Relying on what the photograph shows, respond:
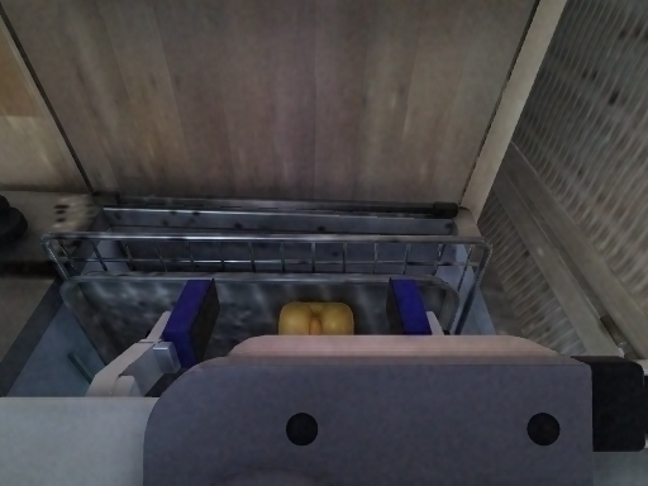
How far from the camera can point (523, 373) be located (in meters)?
0.067

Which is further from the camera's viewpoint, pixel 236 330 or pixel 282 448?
pixel 236 330

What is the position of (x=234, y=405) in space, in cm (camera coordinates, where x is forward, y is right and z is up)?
(6.7, -1.7, -3.0)

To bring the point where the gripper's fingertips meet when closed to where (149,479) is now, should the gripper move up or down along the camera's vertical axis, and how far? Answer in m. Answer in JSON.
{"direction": "down", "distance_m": 0.020}

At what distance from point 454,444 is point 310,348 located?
0.113 feet

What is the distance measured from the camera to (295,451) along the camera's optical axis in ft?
0.220

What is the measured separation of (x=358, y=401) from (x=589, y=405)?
4.3 centimetres

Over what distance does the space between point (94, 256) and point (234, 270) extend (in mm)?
106

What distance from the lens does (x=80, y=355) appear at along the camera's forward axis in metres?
0.265

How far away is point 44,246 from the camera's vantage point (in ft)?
0.713

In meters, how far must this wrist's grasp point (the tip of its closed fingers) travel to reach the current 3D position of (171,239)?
0.094

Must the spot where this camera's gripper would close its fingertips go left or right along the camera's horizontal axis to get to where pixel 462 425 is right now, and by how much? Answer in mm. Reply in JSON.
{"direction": "right", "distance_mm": 36}

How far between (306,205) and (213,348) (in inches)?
5.24

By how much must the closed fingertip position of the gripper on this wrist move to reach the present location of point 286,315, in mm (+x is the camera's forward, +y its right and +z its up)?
(58, -13, -22)

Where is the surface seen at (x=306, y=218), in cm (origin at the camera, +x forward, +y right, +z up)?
(28.7, -1.4, 2.0)

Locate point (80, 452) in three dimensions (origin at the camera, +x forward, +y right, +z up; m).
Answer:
(0.091, -0.061, -0.053)

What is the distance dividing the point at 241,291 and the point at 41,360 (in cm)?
13.1

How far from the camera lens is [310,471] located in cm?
6.7

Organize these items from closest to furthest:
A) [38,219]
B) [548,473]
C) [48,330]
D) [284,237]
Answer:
[548,473] → [284,237] → [48,330] → [38,219]

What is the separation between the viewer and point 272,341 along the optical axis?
0.090 metres

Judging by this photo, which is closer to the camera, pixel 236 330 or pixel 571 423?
pixel 571 423

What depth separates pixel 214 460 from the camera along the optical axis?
0.220 feet

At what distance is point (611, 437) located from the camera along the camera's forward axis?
0.245ft

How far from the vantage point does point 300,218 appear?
28.7cm

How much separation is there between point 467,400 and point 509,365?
10 mm

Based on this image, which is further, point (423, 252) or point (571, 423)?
point (423, 252)

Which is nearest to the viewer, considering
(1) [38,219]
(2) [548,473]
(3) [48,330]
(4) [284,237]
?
(2) [548,473]
